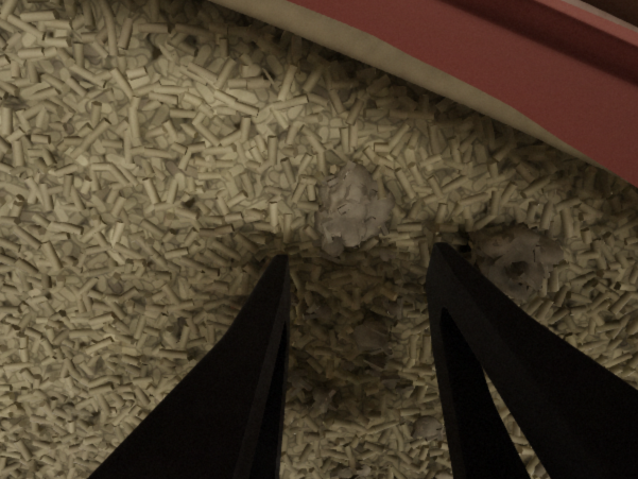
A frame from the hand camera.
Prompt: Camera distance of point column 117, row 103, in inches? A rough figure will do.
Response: 4 in from the camera.

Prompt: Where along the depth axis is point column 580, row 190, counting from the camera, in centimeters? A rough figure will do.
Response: Around 12 cm.

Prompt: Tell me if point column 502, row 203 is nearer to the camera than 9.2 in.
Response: Yep.

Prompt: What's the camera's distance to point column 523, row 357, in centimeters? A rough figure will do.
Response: Around 6 cm.

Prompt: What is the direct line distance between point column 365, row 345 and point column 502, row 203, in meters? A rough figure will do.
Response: roughly 0.05 m

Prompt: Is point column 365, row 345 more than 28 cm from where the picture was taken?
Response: Nope.

